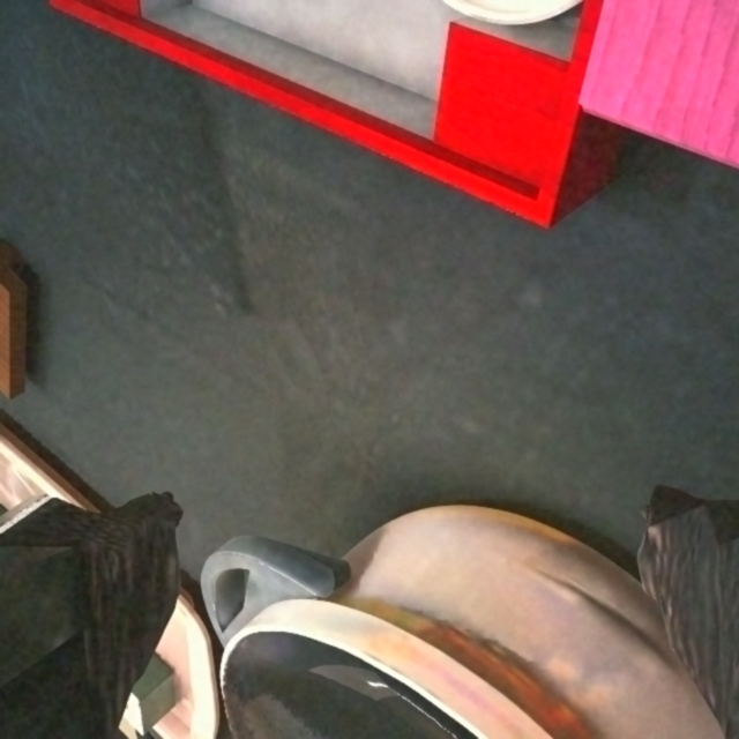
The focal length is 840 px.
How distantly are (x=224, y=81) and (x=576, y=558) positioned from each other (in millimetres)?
115

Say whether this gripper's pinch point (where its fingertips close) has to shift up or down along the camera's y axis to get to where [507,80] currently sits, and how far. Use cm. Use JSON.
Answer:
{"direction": "up", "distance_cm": 6.2}

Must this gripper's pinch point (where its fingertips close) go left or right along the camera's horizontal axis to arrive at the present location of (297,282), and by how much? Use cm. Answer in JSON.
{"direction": "left", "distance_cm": 2.3}

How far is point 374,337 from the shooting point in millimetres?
196

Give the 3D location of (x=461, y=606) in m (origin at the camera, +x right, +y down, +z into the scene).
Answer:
(0.017, 0.045, 0.158)

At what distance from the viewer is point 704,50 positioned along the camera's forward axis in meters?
0.099

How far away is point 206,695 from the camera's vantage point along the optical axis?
0.355 m

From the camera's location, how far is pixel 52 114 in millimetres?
239

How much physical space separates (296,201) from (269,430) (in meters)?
0.079

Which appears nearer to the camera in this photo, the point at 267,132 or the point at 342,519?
the point at 267,132

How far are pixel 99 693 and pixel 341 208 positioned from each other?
0.399ft

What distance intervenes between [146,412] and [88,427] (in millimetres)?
52

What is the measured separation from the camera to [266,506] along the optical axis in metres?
0.268

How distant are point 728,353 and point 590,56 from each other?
0.193 ft

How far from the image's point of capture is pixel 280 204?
19.5cm

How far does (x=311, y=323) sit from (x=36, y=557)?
139 mm

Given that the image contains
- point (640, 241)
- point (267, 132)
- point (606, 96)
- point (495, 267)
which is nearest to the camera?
point (606, 96)

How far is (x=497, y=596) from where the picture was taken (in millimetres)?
160

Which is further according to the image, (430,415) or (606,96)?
(430,415)

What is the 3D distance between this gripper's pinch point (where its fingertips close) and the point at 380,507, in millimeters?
119

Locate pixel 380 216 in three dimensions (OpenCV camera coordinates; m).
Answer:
(0.002, -0.032, 0.176)

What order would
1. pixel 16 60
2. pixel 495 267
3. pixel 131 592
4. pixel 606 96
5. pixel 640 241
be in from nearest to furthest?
pixel 131 592 → pixel 606 96 → pixel 640 241 → pixel 495 267 → pixel 16 60

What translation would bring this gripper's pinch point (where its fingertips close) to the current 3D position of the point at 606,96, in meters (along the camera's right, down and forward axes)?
(0.026, -0.056, 0.000)

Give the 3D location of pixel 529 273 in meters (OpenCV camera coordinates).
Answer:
(0.030, -0.018, 0.158)

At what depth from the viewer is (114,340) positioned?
0.280 metres

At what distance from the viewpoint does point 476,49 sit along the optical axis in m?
0.123

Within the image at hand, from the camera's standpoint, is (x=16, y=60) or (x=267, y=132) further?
(x=16, y=60)
